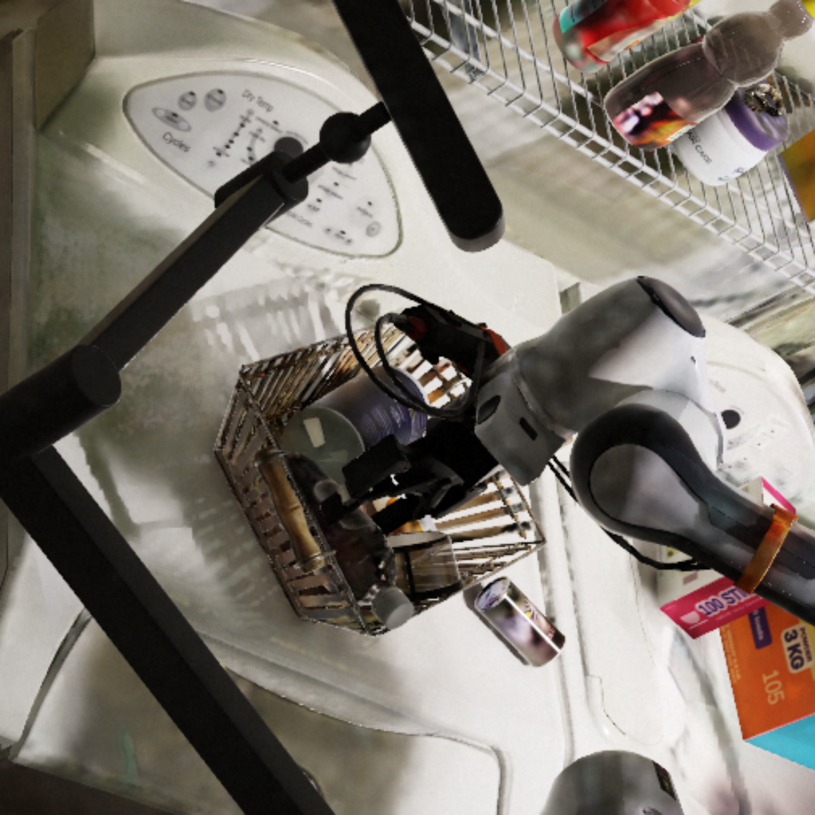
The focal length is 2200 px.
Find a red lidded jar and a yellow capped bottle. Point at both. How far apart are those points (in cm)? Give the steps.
Red lidded jar: at (586, 31), depth ≈ 205.1 cm
Yellow capped bottle: at (743, 42), depth ≈ 200.8 cm
Gap across the image ≈ 13.6 cm
Depth gap = 205.1 − 200.8 = 4.3 cm
Total distance = √(gap across the image² + depth gap²) = √(13.6² + 4.3²) = 14.3 cm
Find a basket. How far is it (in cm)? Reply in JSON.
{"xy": [294, 515], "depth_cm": 177.3}
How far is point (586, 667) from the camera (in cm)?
221.4
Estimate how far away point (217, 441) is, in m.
1.942
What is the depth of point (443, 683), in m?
2.040
